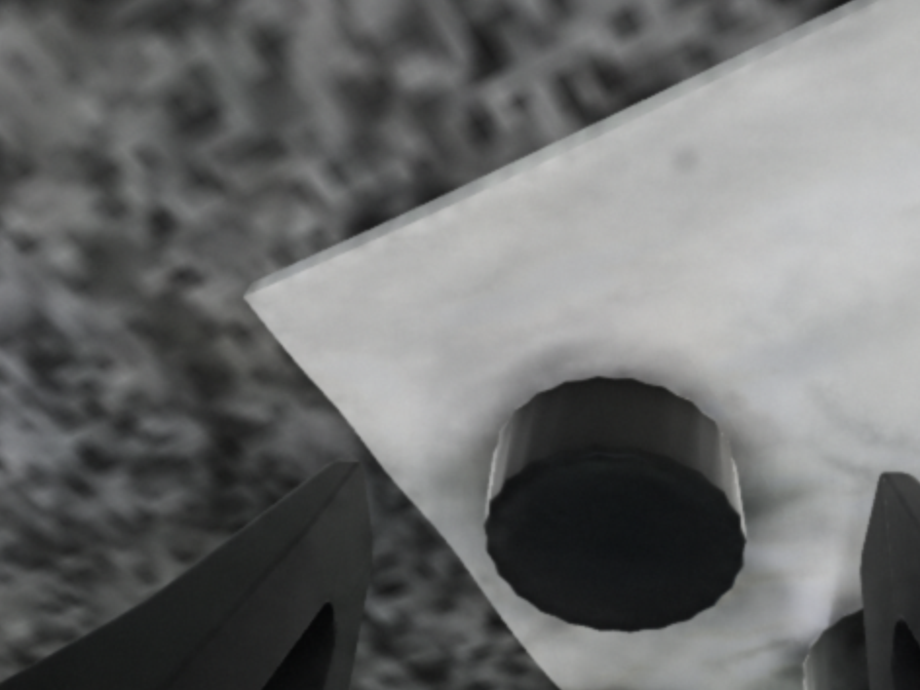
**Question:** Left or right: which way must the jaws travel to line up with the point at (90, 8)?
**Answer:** left

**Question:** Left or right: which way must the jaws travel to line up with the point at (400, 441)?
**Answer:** left

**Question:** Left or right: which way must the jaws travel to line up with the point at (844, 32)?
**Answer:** right

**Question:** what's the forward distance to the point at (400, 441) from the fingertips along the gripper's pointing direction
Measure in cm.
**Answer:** 0.8 cm

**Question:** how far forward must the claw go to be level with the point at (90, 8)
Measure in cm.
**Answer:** 1.0 cm

